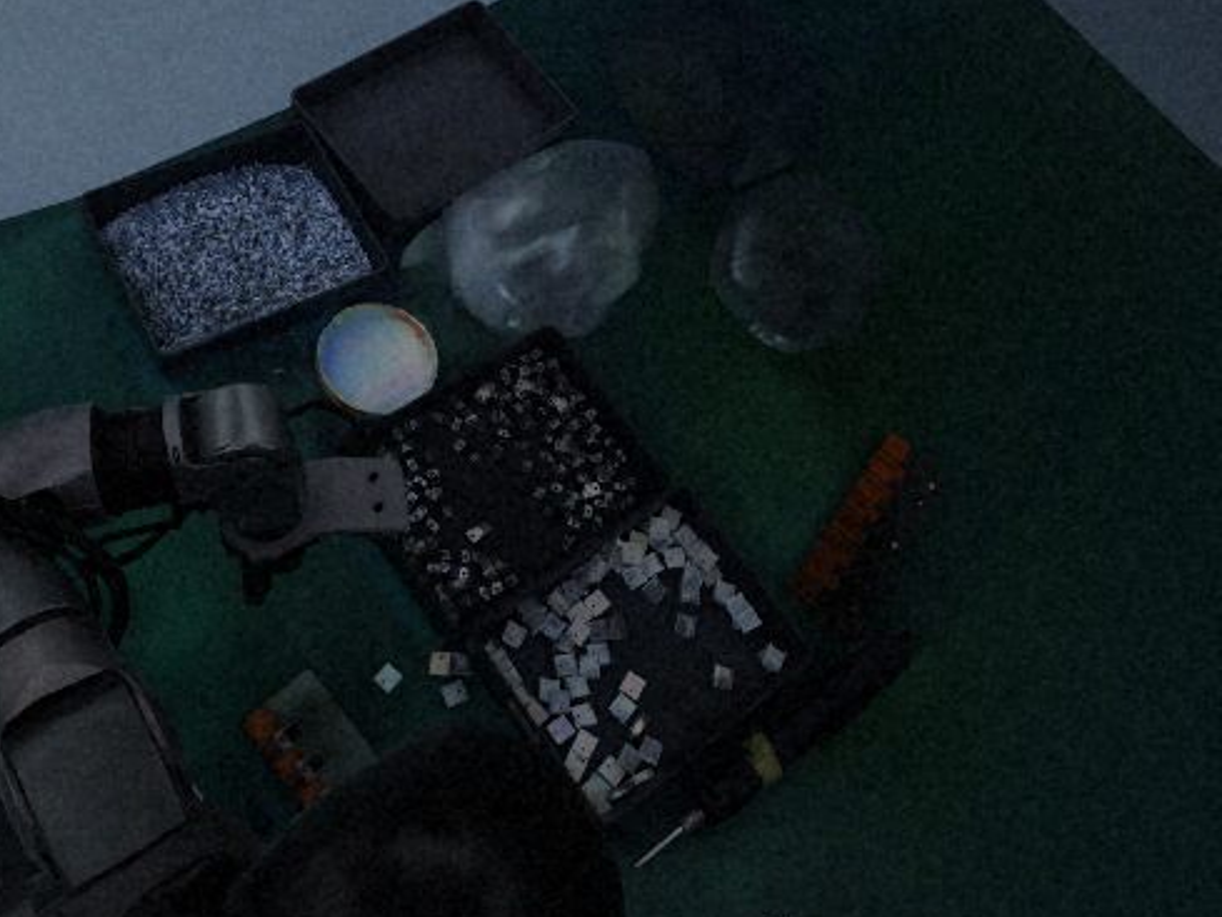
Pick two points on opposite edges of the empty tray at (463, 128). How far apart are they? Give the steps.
Actual size ~ 15.5 cm
Opposite edges: (390, 40), (476, 184)
Size in pixels = sqrt((476 - 390)**2 + (184 - 40)**2) = 168 px
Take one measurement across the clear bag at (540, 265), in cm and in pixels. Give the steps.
Actual size ~ 16.3 cm
Opposite edges: (495, 175), (576, 337)
Size in pixels = sqrt((576 - 495)**2 + (337 - 175)**2) = 181 px
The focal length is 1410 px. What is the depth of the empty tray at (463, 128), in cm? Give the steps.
Depth = focal length * actual size / size in pixels = 1410 * 15.5 / 168 = 130.1 cm
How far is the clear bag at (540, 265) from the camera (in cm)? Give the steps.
Depth = focal length * actual size / size in pixels = 1410 * 16.3 / 181 = 127.0 cm
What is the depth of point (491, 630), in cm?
104.4
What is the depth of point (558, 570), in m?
1.043
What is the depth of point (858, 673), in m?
1.054
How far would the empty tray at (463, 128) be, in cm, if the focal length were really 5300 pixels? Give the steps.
Depth = focal length * actual size / size in pixels = 5300 * 15.5 / 168 = 489.0 cm
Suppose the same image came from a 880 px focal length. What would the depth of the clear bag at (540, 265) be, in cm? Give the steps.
Depth = focal length * actual size / size in pixels = 880 * 16.3 / 181 = 79.2 cm
